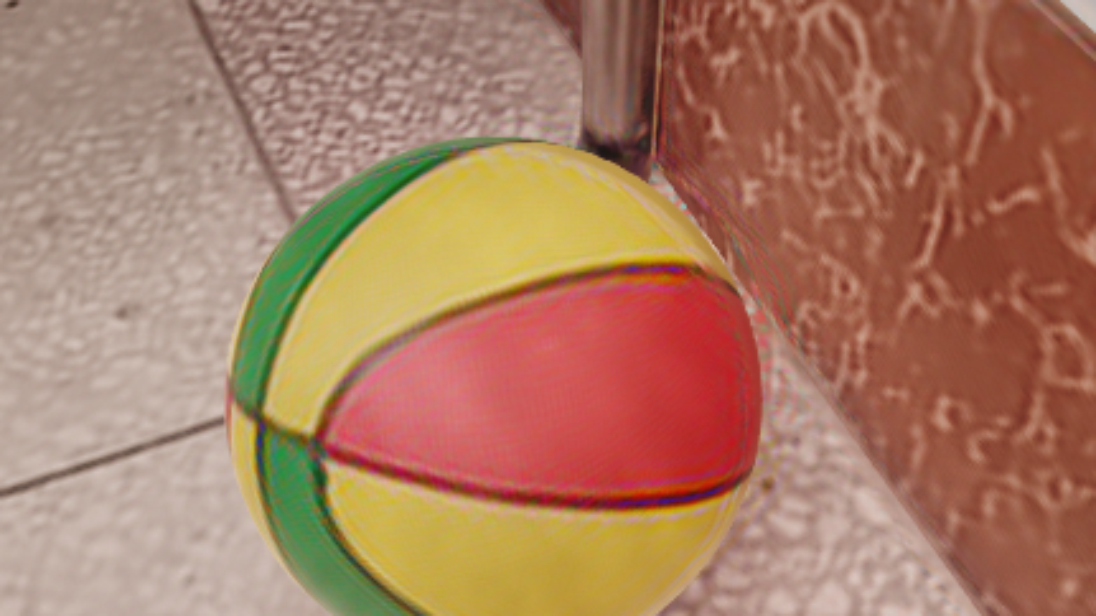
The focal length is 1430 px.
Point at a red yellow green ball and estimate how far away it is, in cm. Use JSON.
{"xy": [471, 362], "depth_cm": 45.4}
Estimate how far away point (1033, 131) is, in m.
0.483
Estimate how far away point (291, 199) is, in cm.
77.3
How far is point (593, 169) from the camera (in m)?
0.511
